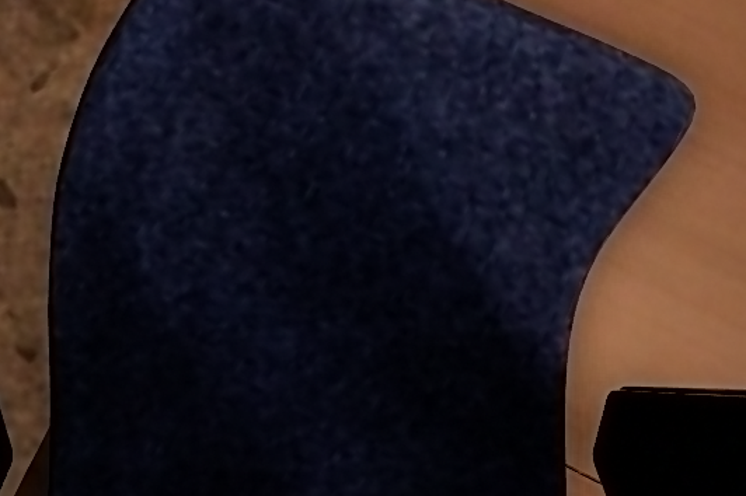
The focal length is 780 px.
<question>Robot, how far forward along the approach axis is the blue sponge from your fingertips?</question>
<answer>0.01 metres</answer>
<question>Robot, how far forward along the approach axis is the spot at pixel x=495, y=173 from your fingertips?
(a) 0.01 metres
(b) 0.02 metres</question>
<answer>b</answer>
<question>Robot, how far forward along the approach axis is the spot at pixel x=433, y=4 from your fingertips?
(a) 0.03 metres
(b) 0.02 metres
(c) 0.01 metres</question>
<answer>a</answer>
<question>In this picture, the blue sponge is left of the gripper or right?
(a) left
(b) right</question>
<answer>b</answer>
